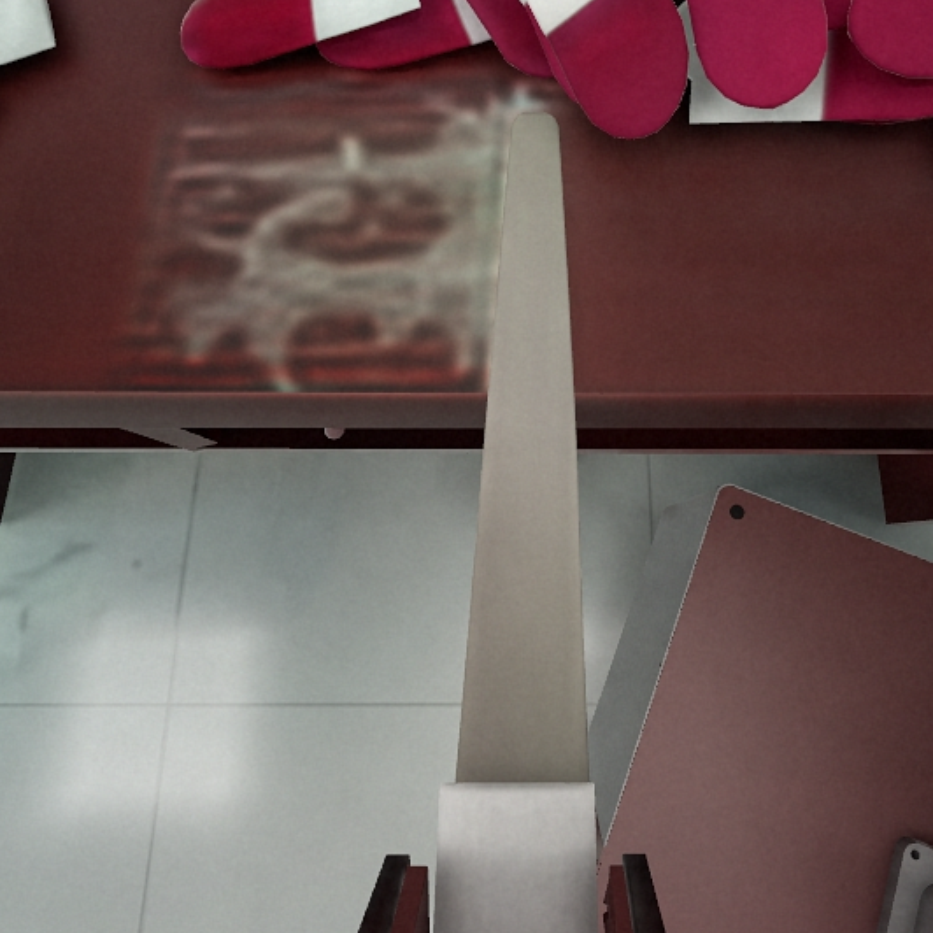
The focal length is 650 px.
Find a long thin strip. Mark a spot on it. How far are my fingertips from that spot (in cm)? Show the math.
Where the fingertips would meet: at (516, 926), depth ≈ 9.7 cm
Long thin strip: at (546, 632), depth ≈ 10.7 cm
Forward = object depth − fingertip depth = 10.7 − 9.7 = 1.0 cm
Right of the fingertips ≈ 0.5 cm
Down from the fingertips ≈ -4.0 cm
Total distance = √(forward² + right² + down²) = √(1.0² + 0.5² + (-4.0)²) = 4.2 cm
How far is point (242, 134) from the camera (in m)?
0.13
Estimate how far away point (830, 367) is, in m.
0.12
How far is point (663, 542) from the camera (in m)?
0.70
